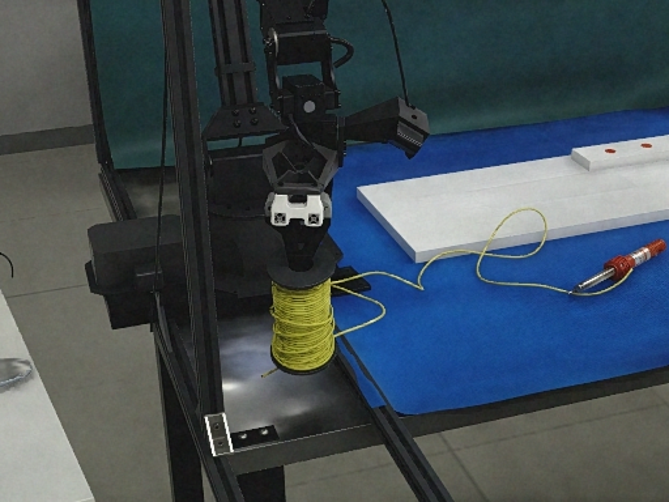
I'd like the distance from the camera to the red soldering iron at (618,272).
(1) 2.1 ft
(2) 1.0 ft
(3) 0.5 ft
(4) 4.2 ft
(4)
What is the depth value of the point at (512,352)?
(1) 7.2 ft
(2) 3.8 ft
(2)
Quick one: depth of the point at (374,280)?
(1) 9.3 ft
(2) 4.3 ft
(2)
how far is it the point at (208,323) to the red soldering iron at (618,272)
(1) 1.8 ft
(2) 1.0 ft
(1)
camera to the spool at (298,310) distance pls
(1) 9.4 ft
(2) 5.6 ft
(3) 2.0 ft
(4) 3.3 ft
(4)
